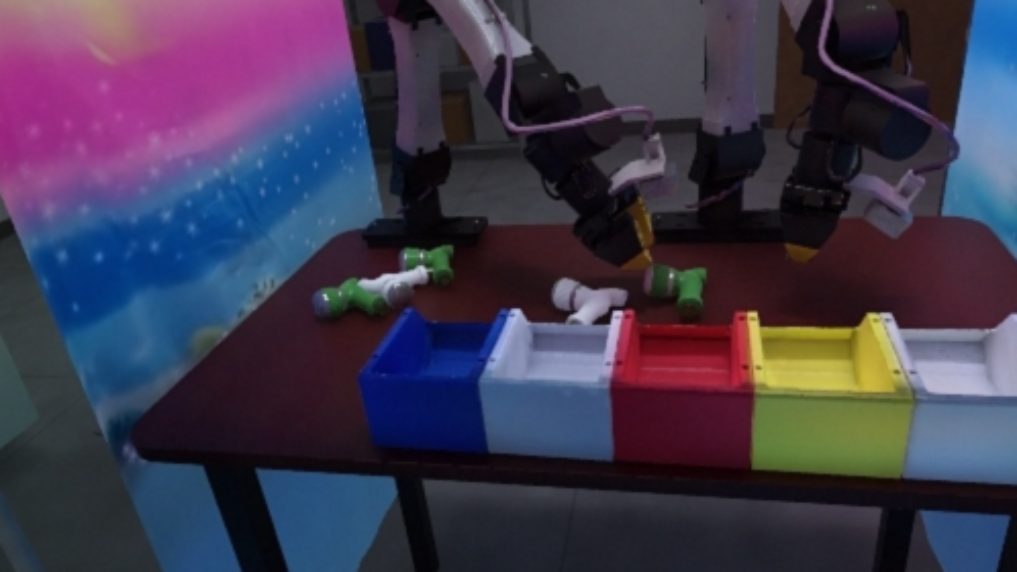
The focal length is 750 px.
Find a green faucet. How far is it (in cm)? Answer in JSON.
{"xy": [674, 280], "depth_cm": 93.5}
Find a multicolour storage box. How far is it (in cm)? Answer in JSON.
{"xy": [660, 401], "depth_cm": 64.7}
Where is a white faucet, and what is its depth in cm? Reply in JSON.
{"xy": [399, 291], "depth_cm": 99.5}
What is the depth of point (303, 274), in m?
1.16
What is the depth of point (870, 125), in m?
0.72
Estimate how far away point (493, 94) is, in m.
0.89
